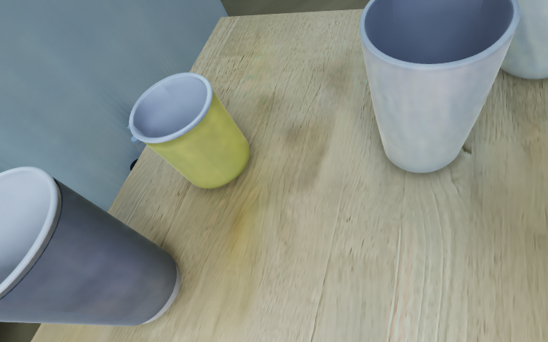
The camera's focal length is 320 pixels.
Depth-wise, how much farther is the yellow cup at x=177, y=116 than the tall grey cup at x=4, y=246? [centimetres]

Depth difference is 9.8 cm.

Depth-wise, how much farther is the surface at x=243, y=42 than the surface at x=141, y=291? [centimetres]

Depth difference is 20.2 cm.

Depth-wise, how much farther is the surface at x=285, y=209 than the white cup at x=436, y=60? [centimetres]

Depth difference is 4.9 cm.

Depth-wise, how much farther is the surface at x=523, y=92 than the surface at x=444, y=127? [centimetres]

Depth difference is 7.1 cm.

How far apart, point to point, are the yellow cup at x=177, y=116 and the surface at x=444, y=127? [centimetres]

It's about 24.3 cm.

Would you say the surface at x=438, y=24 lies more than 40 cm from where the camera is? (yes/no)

no

